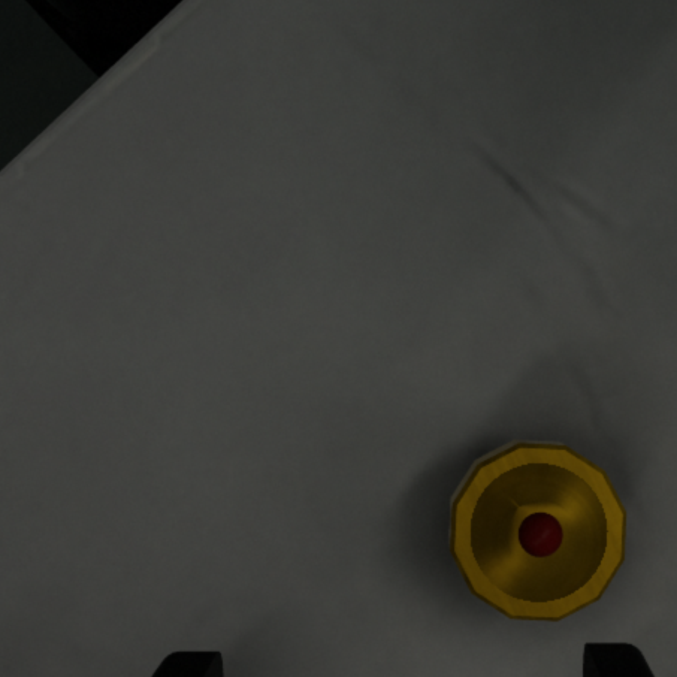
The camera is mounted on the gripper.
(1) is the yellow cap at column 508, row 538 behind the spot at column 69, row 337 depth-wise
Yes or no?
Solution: No
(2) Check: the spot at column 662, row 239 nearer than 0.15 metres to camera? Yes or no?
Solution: No
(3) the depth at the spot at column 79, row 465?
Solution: Around 0.239 metres
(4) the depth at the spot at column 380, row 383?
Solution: Around 0.235 metres
